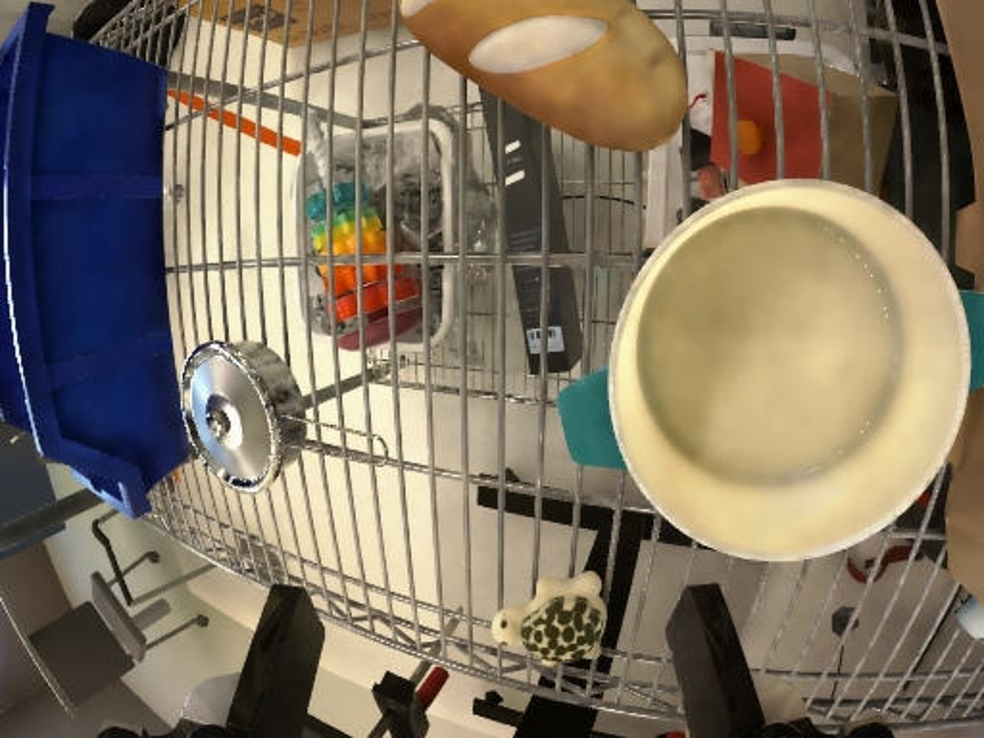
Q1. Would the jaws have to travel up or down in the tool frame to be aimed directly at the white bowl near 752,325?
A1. up

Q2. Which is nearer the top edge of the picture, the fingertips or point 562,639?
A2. the fingertips

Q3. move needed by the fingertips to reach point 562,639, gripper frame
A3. 3.4 cm to the right; 12.8 cm down; 5.2 cm forward

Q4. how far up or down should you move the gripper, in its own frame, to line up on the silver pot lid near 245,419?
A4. 5.6 cm down

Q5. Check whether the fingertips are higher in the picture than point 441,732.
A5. yes

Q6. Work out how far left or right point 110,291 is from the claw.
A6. 26.3 cm to the left

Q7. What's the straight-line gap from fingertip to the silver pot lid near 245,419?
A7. 21.1 cm

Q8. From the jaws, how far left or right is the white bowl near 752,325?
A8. 10.5 cm to the right

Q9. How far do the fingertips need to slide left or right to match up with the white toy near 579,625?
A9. 4.3 cm to the right

